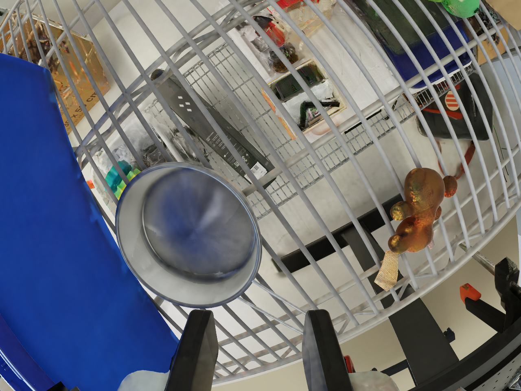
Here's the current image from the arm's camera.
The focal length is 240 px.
Follow the gripper's pointing line: does it get within 30 millimetres of the silver pan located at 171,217? Reply YES or NO. -> NO
To center the brown toy located at 428,185 on the gripper's axis, what sideways and vertical motion is required? -> Needs 99 millimetres to the right and 41 millimetres up to point at the brown toy located at 428,185.
Is the gripper's aim off point 423,183 by no more than 48 millimetres? Reply YES or NO. -> NO
For the fingertips to meet point 17,140, what sideways, vertical and forward/back shift is required? -> About 159 millimetres to the left, 75 millimetres up and 42 millimetres forward.
What's the approach-axis offset to the brown toy located at 428,185 from the fingertips? -> 54 millimetres forward.
How far should the end effector advance along its axis to be level with point 423,183? -> 55 millimetres or so.
Find: distance between gripper tips and point 198,218. -> Point 198,218 is 100 millimetres away.
